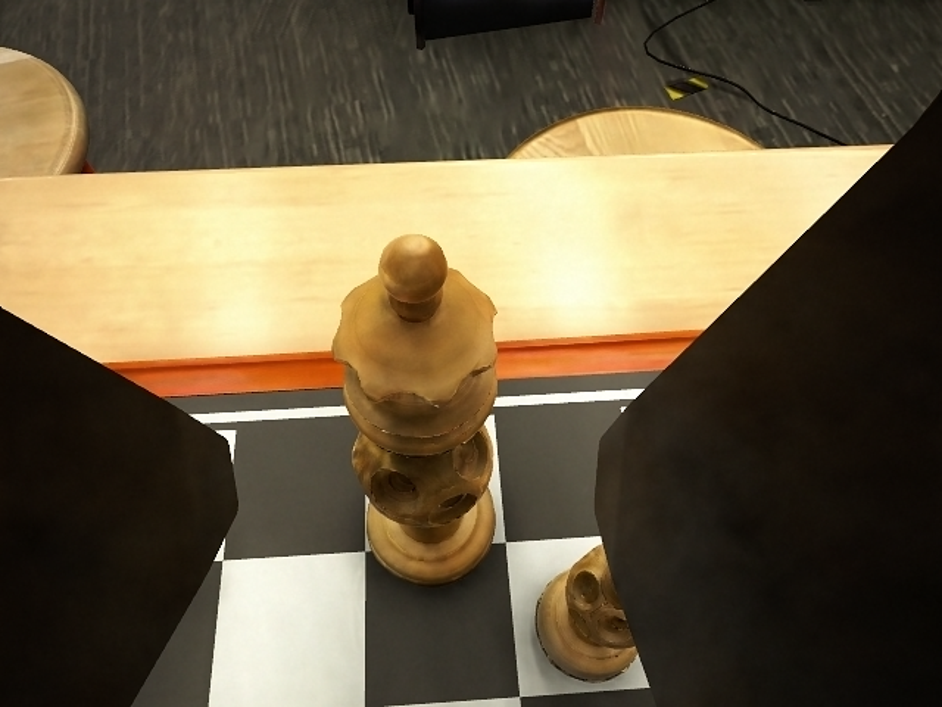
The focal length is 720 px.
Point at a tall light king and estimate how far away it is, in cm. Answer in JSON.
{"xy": [411, 404], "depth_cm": 11.8}
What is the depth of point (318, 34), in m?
1.854
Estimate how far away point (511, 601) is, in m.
0.195
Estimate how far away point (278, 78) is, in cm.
177.9
